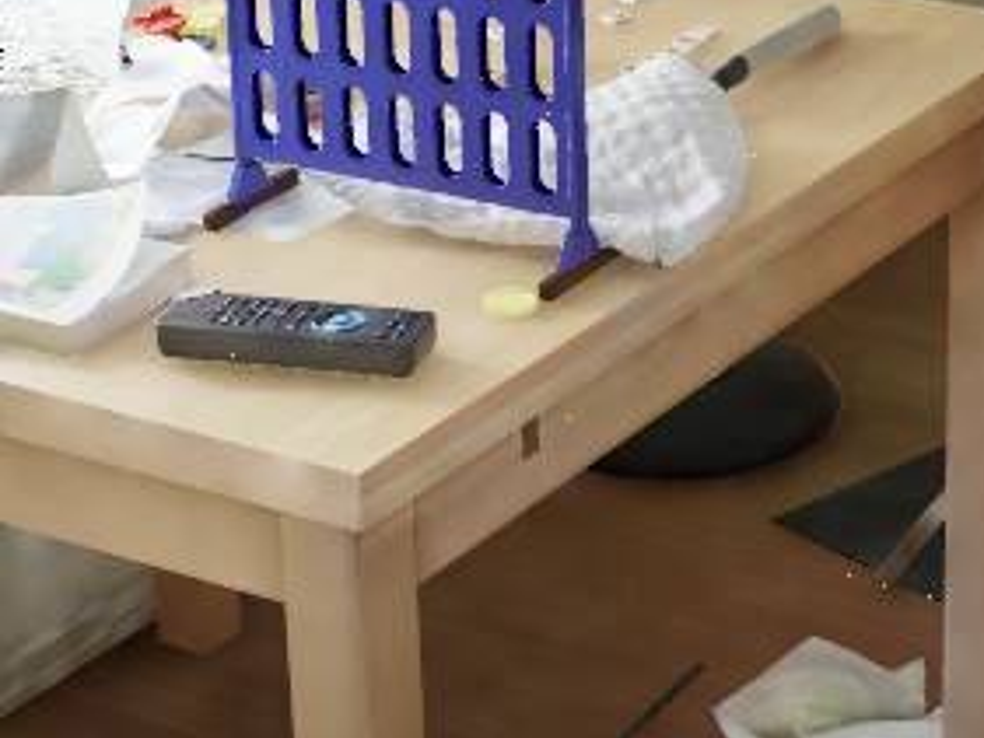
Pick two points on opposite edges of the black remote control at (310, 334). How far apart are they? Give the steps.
Physical span ≈ 16.6 cm
Opposite edges: (154, 320), (433, 345)
Span in the image = √((433 − 154)² + (345 − 320)²) = 280 px
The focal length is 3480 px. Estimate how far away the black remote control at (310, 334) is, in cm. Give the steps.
Depth = focal length × physical span ÷ span in the image = 3480 × 16.6 ÷ 280 = 206.3 cm
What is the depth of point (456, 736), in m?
3.110
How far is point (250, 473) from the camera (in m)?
1.958
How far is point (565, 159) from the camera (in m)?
2.144
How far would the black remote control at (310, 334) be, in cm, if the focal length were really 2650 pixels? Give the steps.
Depth = focal length × physical span ÷ span in the image = 2650 × 16.6 ÷ 280 = 157.1 cm
